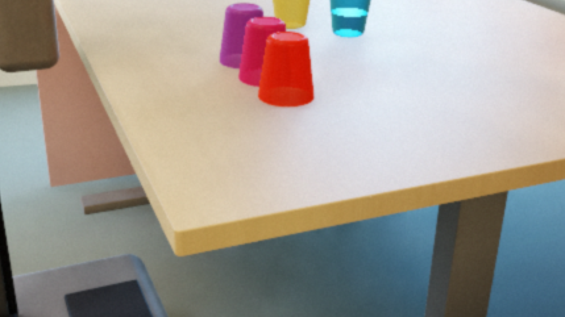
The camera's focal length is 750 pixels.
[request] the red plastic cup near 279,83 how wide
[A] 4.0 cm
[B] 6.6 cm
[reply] [B] 6.6 cm
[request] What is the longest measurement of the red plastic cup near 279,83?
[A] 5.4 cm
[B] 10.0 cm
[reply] [B] 10.0 cm
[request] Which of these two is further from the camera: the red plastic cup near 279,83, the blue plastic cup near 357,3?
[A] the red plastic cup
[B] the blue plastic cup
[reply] [B] the blue plastic cup
